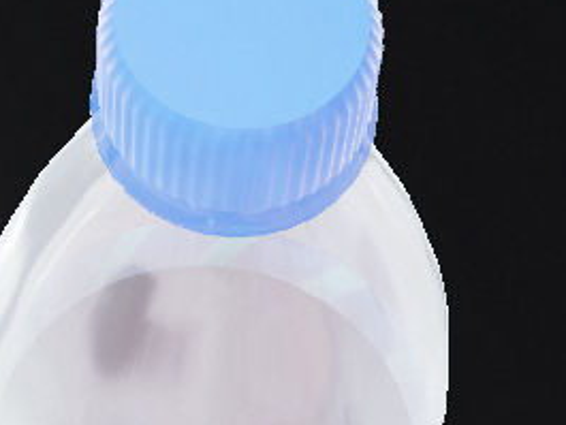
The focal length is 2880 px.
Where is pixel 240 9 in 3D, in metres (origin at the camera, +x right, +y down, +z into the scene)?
(-0.004, -0.021, 0.303)

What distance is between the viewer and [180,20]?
30.2cm

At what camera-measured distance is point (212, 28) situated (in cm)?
30.2

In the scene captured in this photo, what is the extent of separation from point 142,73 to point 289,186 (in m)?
0.021

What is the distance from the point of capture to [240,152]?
0.298 metres

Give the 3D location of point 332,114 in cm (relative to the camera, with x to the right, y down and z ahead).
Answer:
(0.5, -1.0, 30.0)

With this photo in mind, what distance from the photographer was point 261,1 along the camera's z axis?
0.304 meters

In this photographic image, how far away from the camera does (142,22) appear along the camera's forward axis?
30.2cm

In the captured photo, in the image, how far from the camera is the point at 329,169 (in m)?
0.310

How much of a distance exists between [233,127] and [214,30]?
0.012 metres

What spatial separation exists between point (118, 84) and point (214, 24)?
0.039 ft

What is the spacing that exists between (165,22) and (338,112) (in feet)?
0.067

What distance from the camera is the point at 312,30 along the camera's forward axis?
30.2 centimetres

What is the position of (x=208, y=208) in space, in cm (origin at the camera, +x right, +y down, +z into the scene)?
(-0.8, 0.0, 31.0)

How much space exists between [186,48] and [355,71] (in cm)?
1.8

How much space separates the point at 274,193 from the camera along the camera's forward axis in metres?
0.308

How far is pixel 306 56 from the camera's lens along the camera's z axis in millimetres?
301
